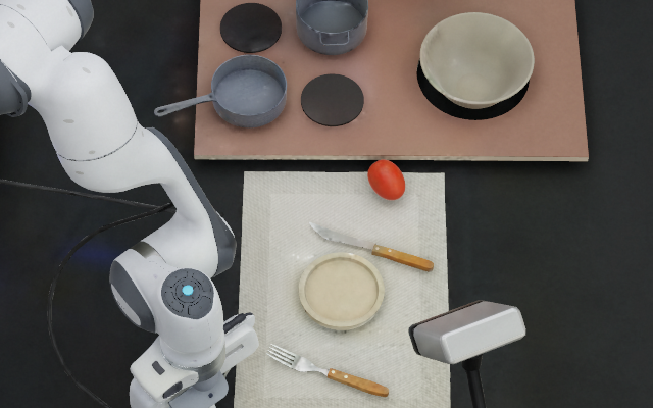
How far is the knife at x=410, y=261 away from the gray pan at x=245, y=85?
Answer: Somewhere around 0.40 m.
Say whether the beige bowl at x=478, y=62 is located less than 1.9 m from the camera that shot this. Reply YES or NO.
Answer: NO.
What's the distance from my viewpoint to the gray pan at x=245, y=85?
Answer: The camera is 3.01 m from the gray pan at x=245, y=85.
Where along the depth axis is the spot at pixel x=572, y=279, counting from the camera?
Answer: It's roughly 2.88 m from the lens.
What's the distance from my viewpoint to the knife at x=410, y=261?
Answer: Around 2.87 m.
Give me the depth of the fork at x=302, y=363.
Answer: The camera is 2.79 m from the fork at x=302, y=363.
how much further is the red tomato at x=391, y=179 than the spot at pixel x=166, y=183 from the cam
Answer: That's about 0.42 m.
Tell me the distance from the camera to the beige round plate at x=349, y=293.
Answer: Depth: 2.85 m.
